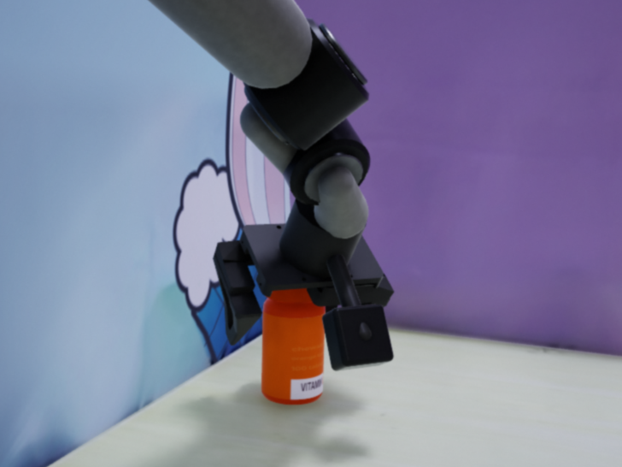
- Which of the surface at [313, 121] or the orange pill bottle at [283, 342] is the shorter distance from the camera?
- The surface at [313, 121].
- How much distance separates the camera from the surface at [268, 138] in mm?
- 492mm.
- Less than 1100mm from the camera: is that where the surface at [269, 268] is? (yes/no)
- Yes.
- Between the orange pill bottle at [283, 342] and the surface at [295, 323], what's the distance in mm?
- 19mm.
- distance camera the surface at [295, 323]
(in mm)
- 639mm.
- How far away does the surface at [243, 2] sit from the point where this was shot in mm?
- 401mm.
- What's the camera's distance to the surface at [241, 287] in mm?
- 590mm.
